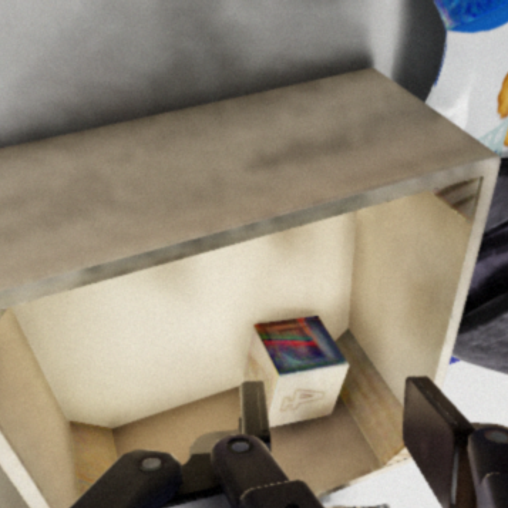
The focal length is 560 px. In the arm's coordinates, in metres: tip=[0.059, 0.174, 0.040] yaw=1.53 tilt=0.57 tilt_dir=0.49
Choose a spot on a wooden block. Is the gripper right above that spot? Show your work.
Wooden block: pixel (293, 353)
Spot straight below the gripper: (263, 285)
Error right in the picture ≈ 0.006 m
Error up in the picture ≈ -0.020 m
Picture right, in the arm's axes = (cos(yaw), sin(yaw)) = (cos(1.53), sin(1.53)) = (0.041, 0.999)
Picture up, in the arm's axes = (-sin(yaw), cos(yaw)) = (-0.999, 0.041)
Move = error right × picture right + error up × picture up = 0.006 × (0.041, 0.999) + (-0.020) × (-0.999, 0.041) = (0.020, 0.005) m
Target = tip + move = (0.059, 0.174) + (0.020, 0.005) = (0.079, 0.179) m
Length of the move = √(0.020² + 0.005²) = 0.021 m
Lined up (within 0.02 m)? 0.021 ≥ 0.02, so no
